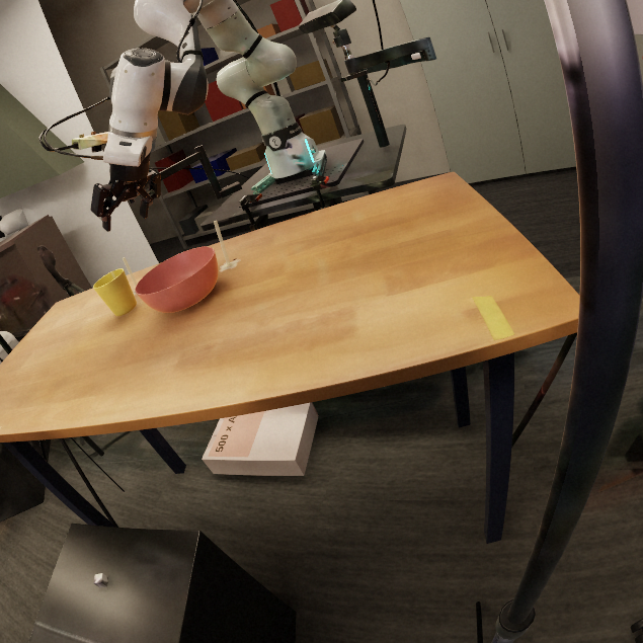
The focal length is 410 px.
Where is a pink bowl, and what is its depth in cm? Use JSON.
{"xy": [164, 286], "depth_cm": 82.5}
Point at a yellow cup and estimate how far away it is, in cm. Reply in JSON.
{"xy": [122, 294], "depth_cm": 81.8}
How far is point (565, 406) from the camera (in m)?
1.016
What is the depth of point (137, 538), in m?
0.617
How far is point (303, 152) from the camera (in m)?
1.167
